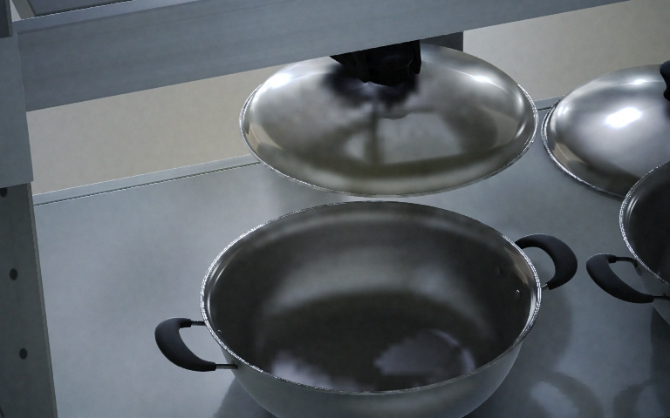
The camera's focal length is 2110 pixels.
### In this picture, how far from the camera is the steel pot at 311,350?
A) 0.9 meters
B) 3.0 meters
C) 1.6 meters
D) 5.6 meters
C

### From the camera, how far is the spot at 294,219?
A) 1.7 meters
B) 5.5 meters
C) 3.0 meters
A

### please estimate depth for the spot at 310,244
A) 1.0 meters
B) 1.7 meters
B

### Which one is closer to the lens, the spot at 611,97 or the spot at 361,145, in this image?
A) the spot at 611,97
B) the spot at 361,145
B

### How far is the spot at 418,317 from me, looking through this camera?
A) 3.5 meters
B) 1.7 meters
B

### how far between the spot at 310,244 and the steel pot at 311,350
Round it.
0.1 meters

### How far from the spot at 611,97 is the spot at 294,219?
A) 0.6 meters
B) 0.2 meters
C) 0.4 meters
C

